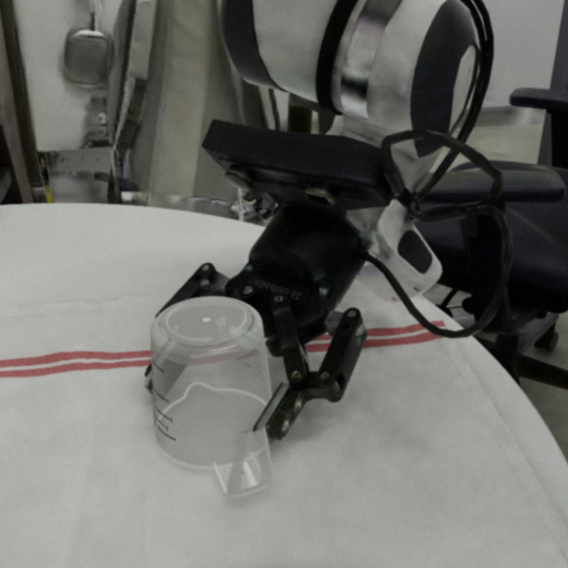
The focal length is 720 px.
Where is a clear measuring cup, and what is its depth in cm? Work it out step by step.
Location: (213, 426)
Opposite edges: (209, 296), (214, 471)
Span in the image = √((214 − 209)² + (471 − 296)²) = 175 px
Physical span ≈ 11.0 cm
Depth = focal length × physical span / span in the image = 720 × 11.0 / 175 = 45.3 cm
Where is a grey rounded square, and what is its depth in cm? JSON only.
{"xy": [86, 55], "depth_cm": 118.7}
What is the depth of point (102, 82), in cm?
121.1
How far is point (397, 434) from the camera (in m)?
0.479
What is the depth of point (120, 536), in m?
0.403
